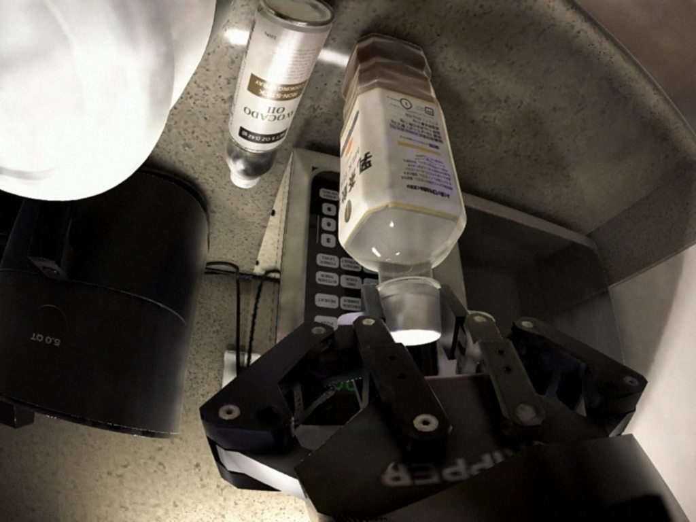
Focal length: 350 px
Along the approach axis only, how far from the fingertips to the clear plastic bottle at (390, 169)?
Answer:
About 0.6cm.
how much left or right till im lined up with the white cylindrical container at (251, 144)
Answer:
Left: 10.5cm.
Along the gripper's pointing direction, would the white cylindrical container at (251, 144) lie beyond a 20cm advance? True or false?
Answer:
False.
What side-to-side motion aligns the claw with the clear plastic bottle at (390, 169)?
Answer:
Left: 0.8cm.
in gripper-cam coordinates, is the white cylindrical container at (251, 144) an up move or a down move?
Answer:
Up.
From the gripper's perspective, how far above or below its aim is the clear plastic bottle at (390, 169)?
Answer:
Up: 6.4cm.
